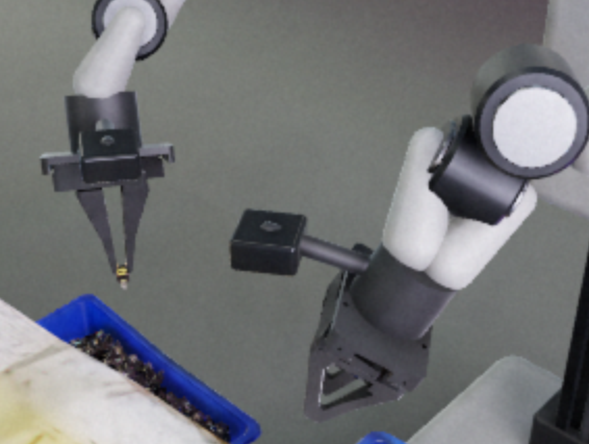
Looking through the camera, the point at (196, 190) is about 7.7 ft away.
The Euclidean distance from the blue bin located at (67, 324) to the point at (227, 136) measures 4.4 ft.
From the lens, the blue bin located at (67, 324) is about 4.2 ft away.
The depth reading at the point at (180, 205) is 7.6 ft.
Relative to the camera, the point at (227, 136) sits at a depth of 8.4 ft.
